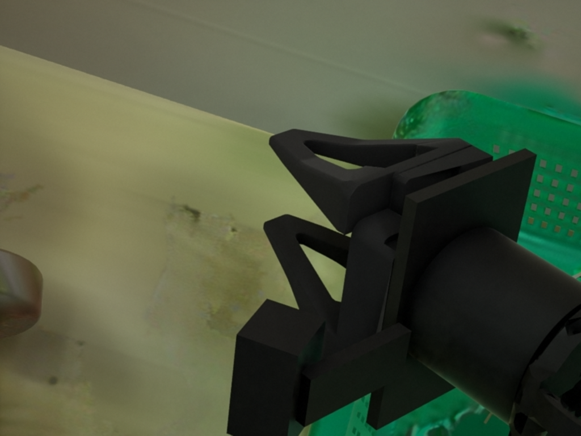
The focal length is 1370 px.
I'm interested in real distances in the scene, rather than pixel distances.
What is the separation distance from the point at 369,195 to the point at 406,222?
0.088ft

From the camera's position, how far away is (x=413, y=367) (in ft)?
1.71

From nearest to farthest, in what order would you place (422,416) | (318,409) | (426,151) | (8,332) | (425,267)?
(318,409) → (425,267) → (426,151) → (8,332) → (422,416)

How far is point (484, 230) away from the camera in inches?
19.88

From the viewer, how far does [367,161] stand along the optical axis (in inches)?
21.56

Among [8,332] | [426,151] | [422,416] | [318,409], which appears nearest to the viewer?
[318,409]

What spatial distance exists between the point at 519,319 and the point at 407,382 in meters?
0.07

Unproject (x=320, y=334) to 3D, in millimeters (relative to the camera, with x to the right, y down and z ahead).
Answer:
(10, 39, 459)

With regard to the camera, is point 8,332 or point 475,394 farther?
point 8,332

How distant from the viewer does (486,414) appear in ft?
2.46

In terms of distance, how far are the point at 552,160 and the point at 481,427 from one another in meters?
0.15

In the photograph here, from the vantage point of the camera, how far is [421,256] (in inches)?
19.23

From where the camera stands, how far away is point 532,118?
0.71 metres

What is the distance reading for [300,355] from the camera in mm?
444

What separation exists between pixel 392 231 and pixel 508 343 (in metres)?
0.06

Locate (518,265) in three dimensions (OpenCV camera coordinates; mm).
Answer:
(81, 17, 486)

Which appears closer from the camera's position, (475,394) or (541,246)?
(475,394)

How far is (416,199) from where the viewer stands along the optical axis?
0.47m

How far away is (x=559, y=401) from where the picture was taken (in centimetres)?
44.6

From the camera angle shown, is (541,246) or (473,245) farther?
(541,246)

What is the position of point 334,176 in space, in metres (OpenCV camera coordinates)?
(0.016, -0.015, 0.504)

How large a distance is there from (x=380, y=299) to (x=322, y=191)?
1.80 inches

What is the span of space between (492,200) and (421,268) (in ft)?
0.13
